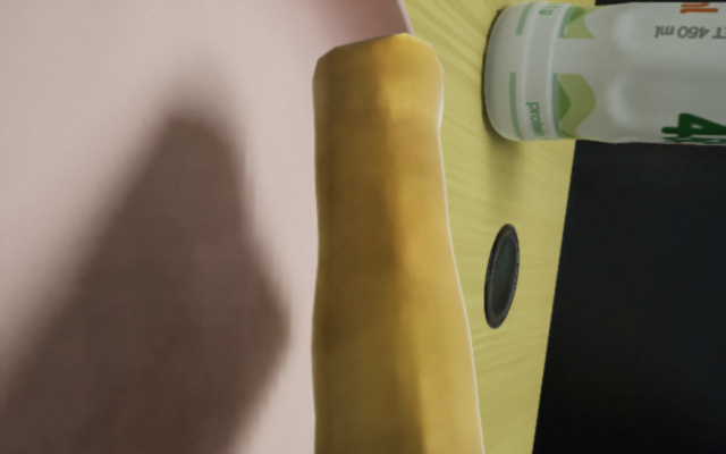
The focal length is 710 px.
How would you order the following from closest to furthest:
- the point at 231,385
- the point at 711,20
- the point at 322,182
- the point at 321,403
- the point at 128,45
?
the point at 321,403, the point at 322,182, the point at 128,45, the point at 231,385, the point at 711,20

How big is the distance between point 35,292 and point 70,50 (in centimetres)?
4.3

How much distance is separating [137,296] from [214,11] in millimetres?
64

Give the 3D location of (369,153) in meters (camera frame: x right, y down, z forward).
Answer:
(0.001, -0.011, 0.106)

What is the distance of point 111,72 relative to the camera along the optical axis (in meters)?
0.134

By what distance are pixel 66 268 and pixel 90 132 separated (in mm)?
25

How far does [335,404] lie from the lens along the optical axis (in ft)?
0.255

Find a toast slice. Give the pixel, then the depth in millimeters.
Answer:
[382, 218], 97 millimeters

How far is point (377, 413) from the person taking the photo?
0.076 metres

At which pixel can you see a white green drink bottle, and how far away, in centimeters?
(605, 87), 30.5 centimeters

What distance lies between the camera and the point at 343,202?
10.0 cm

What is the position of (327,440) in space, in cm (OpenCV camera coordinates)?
(-0.4, 2.3, 7.5)

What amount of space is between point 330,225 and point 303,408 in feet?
0.414

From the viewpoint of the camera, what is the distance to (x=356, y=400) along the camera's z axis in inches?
3.06

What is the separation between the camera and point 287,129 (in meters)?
0.187

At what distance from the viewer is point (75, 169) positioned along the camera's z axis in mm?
129

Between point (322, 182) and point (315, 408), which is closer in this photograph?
point (315, 408)

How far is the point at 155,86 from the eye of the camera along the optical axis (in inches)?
5.68

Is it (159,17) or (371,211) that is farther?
(159,17)
